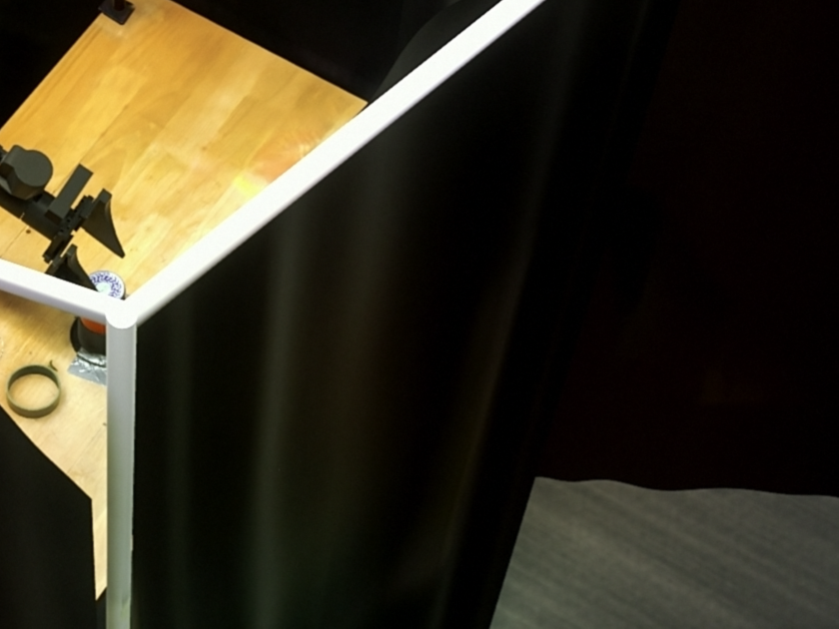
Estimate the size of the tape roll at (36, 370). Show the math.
Physical size ~ 8.4 cm
Opposite edges: (5, 397), (60, 385)
Size in pixels = sqrt((60 - 5)**2 + (397 - 385)**2) = 56 px
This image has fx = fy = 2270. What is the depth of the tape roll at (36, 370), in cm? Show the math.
Depth = focal length * physical size / size in pixels = 2270 * 8.4 / 56 = 340.5 cm
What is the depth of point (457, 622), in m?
3.996
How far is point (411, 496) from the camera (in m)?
3.294
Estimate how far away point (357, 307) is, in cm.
262.0
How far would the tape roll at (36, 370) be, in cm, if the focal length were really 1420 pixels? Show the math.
Depth = focal length * physical size / size in pixels = 1420 * 8.4 / 56 = 213.0 cm
